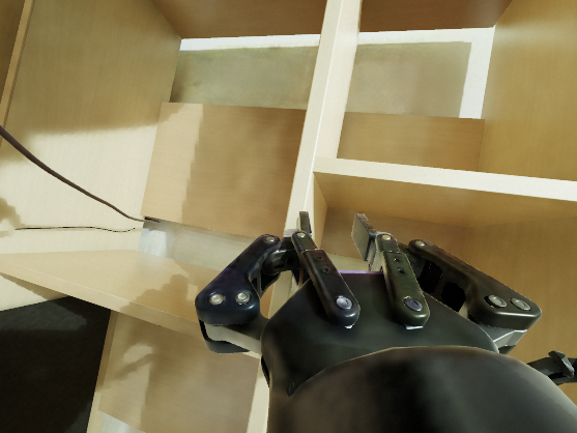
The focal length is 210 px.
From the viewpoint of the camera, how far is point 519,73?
31.0 cm

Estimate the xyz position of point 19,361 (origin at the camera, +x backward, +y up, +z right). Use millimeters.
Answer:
(-371, -255, -468)

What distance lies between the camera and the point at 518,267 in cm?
23.9

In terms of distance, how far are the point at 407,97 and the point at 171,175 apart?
594 millimetres

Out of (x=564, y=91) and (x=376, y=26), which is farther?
(x=376, y=26)

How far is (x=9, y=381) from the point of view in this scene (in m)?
0.36

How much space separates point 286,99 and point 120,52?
0.36m

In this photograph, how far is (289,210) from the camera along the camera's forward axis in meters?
0.21

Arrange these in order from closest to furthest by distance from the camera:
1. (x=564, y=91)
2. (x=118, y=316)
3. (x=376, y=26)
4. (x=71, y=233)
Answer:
1. (x=564, y=91)
2. (x=71, y=233)
3. (x=376, y=26)
4. (x=118, y=316)

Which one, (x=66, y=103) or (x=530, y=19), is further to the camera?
(x=66, y=103)

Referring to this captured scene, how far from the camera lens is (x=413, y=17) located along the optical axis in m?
0.42

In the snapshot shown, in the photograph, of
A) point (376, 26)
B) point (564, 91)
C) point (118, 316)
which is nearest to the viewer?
point (564, 91)

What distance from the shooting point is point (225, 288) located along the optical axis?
8.4cm

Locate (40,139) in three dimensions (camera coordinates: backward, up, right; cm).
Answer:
(-37.4, 12.6, -41.2)

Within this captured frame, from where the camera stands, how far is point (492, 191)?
6.72 inches

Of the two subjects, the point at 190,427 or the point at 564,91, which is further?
the point at 190,427

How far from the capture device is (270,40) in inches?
22.85

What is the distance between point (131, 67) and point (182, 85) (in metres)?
0.16

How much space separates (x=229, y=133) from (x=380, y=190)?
40.7 cm

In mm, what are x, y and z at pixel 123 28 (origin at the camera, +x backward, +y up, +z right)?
(-470, 389, -341)

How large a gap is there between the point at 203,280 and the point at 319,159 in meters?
0.31

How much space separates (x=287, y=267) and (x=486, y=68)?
0.63 metres

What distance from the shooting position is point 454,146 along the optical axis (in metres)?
0.38
